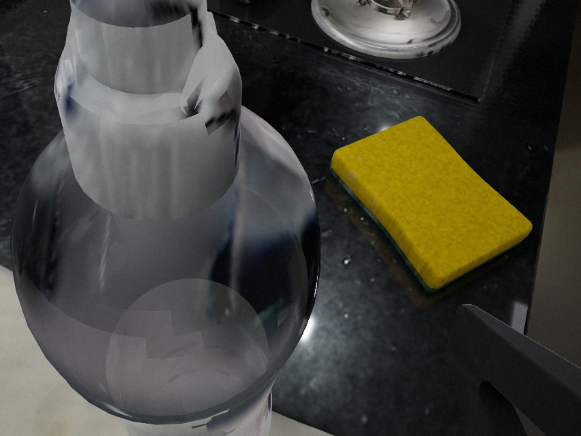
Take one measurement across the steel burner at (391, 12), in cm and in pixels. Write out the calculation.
Physical size ~ 13.3 cm
Opposite edges: (311, 0), (460, 24)
Size in the image = sqrt((460 - 311)**2 + (24 - 0)**2) = 151 px
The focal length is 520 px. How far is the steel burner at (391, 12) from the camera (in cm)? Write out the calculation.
Distance = focal length * physical size / size in the image = 520 * 13.3 / 151 = 45.8 cm
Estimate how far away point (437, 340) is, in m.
0.292
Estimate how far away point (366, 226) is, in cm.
33.7
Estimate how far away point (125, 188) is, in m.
0.079
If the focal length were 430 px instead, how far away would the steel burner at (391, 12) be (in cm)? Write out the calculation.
Distance = focal length * physical size / size in the image = 430 * 13.3 / 151 = 37.9 cm
